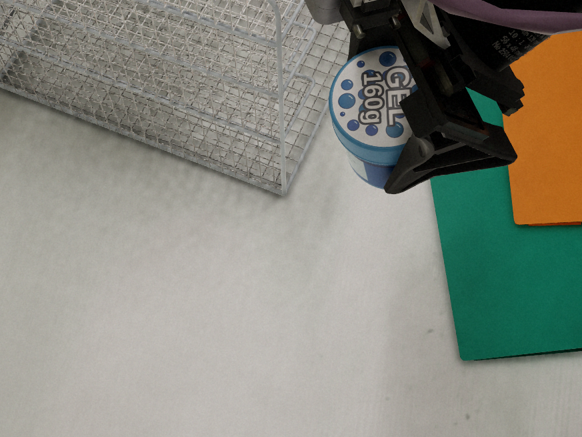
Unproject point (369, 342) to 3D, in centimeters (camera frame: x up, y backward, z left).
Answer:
(-10.1, -68.7, -6.4)

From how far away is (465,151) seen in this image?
0.461 meters

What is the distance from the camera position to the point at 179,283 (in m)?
0.717

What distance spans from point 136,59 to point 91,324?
26.3 centimetres

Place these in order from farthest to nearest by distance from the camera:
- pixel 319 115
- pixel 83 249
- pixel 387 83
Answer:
pixel 319 115
pixel 83 249
pixel 387 83

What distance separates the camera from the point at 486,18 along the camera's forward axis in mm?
304

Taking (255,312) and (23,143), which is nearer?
(255,312)

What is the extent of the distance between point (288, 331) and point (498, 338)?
17.0 centimetres

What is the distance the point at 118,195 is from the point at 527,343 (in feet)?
1.220

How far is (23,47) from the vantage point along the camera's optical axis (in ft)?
2.348

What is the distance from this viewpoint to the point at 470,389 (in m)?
0.667

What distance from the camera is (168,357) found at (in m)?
0.689

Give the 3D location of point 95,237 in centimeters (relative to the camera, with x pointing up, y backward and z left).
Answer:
(-1.6, -73.9, 16.9)

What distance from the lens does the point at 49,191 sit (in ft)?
2.494

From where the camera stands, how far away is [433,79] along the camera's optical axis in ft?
1.341

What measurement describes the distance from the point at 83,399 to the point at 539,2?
1.534 ft

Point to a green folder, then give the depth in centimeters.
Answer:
(554, 291), 68.8 centimeters
